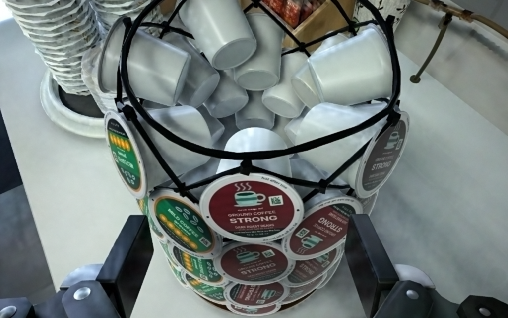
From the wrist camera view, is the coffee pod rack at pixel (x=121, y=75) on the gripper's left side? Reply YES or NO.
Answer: YES
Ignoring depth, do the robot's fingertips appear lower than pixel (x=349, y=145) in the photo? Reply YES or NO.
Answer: YES.
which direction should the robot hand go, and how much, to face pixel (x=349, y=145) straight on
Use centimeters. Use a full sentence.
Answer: For a straight-on approach to pixel (x=349, y=145), shift the end effector 5.0 cm right and 2.3 cm up.
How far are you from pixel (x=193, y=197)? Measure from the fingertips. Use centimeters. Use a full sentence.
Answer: Distance from the claw tips to pixel (x=193, y=197) is estimated at 3.3 cm.
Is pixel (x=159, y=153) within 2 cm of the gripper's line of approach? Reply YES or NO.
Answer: NO
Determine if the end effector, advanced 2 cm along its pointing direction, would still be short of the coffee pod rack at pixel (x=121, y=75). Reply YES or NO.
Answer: YES
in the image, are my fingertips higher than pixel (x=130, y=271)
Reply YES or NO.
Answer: YES.
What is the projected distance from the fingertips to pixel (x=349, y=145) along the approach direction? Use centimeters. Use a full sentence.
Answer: Ignoring sideways offset, pixel (x=349, y=145) is ahead of the fingertips along the tool axis by 2.5 cm.
